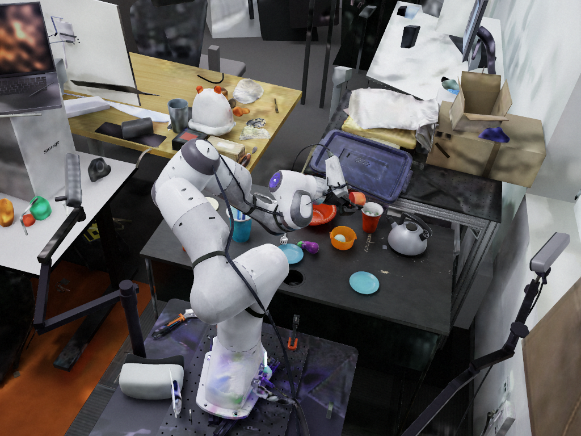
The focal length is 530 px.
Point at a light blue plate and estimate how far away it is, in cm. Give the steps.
Location: (366, 281)
Edges: (349, 282), (378, 282)
Span in the image = 378 - 349 = 29 px
Real span ≈ 9.9 cm
Depth = focal length · real span / span in the image = 530 · 9.9 / 29 = 180.9 cm
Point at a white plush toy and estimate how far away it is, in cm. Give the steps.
Location: (213, 110)
Edges: (209, 135), (220, 86)
Span in the image = √((220 - 209)² + (135 - 86)²) = 50 px
Real span ≈ 20.6 cm
Depth = focal length · real span / span in the image = 530 · 20.6 / 50 = 218.4 cm
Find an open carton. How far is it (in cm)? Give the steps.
Location: (470, 105)
Edges: (451, 106), (510, 93)
Span in the image = √((510 - 451)² + (106 - 93)²) = 60 px
Real span ≈ 23.3 cm
Depth = focal length · real span / span in the image = 530 · 23.3 / 60 = 205.8 cm
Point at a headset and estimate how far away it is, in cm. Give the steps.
Location: (147, 378)
Edges: (119, 382), (182, 386)
Span in the image = √((182 - 119)² + (386 - 382)²) = 63 px
Real span ≈ 15.8 cm
Depth = focal length · real span / span in the image = 530 · 15.8 / 63 = 132.9 cm
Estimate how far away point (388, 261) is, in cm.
184.9
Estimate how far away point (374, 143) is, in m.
2.128
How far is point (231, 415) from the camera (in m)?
1.308
